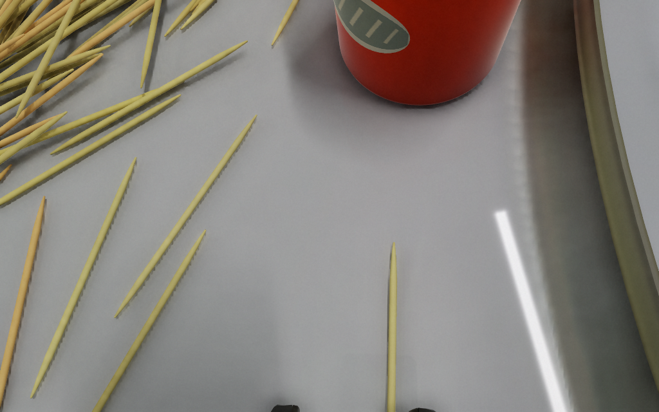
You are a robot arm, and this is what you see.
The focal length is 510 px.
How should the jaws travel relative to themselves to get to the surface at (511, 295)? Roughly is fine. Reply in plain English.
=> 3 centimetres right, 1 centimetre up and 3 centimetres forward.
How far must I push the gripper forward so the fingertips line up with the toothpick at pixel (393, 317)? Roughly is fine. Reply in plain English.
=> 2 centimetres.
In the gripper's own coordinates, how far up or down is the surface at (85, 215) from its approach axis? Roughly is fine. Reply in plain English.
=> In the gripper's own frame, the vertical correction needed to align with the surface at (85, 215) is 2 centimetres up.
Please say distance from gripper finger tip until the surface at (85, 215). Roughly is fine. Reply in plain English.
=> 8 centimetres.
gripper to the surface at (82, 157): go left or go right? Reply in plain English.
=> Easy: left.
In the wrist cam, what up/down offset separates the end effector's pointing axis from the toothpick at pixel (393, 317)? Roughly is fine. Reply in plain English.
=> Just 1 centimetre up.
